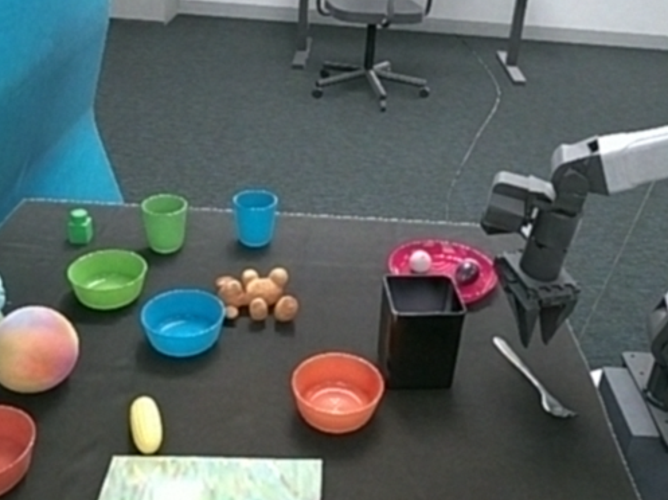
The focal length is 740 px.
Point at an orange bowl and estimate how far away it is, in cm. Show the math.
Position in the image: (332, 387)
Opposite edges: (294, 393), (381, 393)
Size in pixels = 381 - 294 = 87 px
Actual size ~ 11.3 cm
Depth = focal length * actual size / size in pixels = 740 * 11.3 / 87 = 96.1 cm
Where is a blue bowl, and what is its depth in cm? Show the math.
Position in the image: (187, 331)
Opposite edges: (142, 323), (221, 323)
Size in pixels = 221 - 142 = 79 px
Actual size ~ 11.5 cm
Depth = focal length * actual size / size in pixels = 740 * 11.5 / 79 = 107.7 cm
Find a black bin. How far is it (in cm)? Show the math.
Position in the image: (409, 329)
Opposite edges: (422, 274), (422, 389)
Size in pixels = 389 - 274 = 115 px
Actual size ~ 15.9 cm
Depth = focal length * actual size / size in pixels = 740 * 15.9 / 115 = 102.3 cm
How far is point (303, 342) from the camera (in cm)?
110.2
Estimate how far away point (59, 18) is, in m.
1.45
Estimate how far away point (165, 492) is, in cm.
82.6
